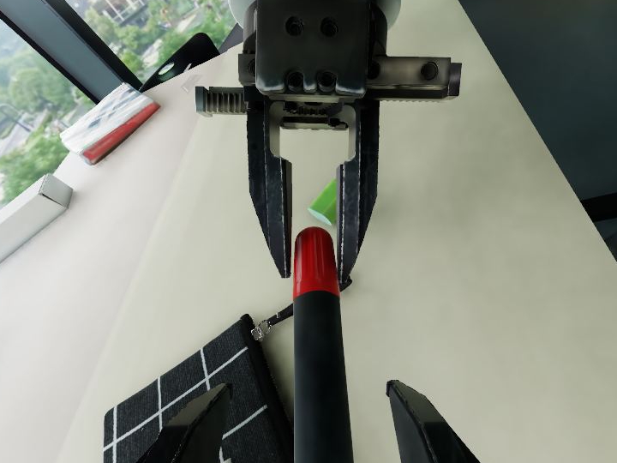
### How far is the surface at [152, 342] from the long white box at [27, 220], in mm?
Around 395 millimetres, point to point.

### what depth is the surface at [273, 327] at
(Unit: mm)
Depth: 234 millimetres.

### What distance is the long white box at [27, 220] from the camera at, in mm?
504 millimetres from the camera.

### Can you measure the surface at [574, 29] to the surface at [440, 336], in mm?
approx 1796 millimetres

